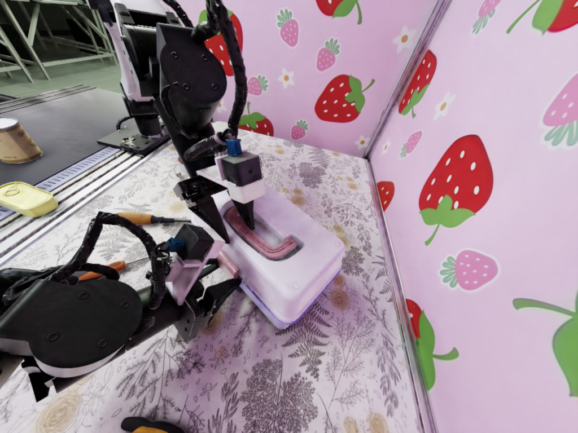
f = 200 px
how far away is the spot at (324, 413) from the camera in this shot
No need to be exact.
The camera is separated from the spot at (324, 413) by 11 inches.

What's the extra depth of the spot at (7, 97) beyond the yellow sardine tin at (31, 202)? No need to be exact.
With the yellow sardine tin at (31, 202) set to zero depth, the spot at (7, 97) sits at 12 inches.

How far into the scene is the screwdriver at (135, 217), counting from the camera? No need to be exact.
The z-distance from the camera to the screwdriver at (135, 217) is 16 inches.

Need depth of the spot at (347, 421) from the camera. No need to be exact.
In camera coordinates, the spot at (347, 421) has a depth of 11 inches.

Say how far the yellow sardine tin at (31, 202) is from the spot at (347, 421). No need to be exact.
The estimated distance from the spot at (347, 421) to the yellow sardine tin at (31, 202) is 27 inches.

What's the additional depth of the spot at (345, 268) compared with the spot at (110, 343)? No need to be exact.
The spot at (345, 268) sits deeper in the scene than the spot at (110, 343), by 12 inches.

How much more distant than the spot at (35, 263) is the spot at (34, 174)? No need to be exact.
Behind the spot at (35, 263), at a greater camera distance, sits the spot at (34, 174), by 5 inches.

